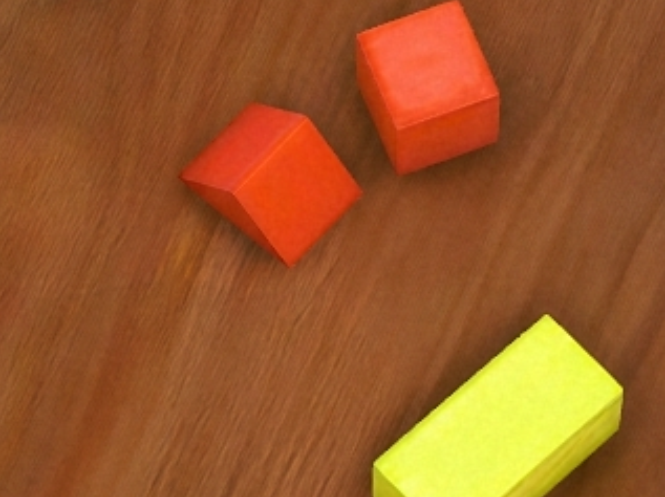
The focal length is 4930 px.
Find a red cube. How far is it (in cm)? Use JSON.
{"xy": [437, 68], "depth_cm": 126.7}
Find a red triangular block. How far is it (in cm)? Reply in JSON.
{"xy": [286, 162], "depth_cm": 127.1}
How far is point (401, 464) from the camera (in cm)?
122.8
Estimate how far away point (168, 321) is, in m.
1.274
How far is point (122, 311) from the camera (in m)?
1.275
